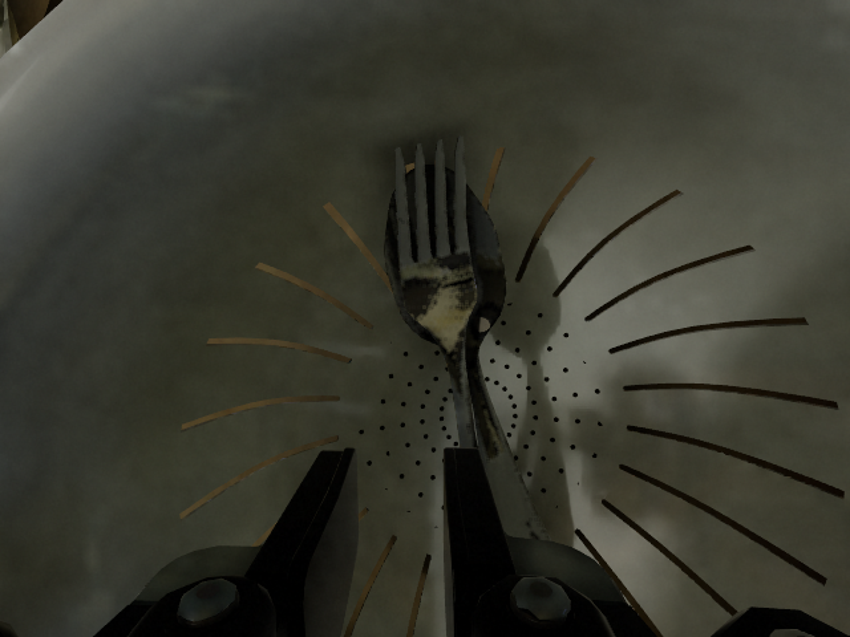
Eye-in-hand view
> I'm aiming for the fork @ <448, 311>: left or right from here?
right
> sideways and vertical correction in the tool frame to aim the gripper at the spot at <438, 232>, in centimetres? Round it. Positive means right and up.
[1, 6]
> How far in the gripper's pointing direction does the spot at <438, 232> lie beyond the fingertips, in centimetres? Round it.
6
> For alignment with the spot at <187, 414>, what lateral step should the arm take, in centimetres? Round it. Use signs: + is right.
-7
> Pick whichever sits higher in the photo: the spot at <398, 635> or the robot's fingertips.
the robot's fingertips
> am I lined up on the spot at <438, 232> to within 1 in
no
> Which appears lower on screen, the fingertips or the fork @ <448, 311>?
the fingertips
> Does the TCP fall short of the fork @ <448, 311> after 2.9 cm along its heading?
yes
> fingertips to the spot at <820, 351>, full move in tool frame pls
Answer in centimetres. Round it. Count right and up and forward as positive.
[13, 2, 5]
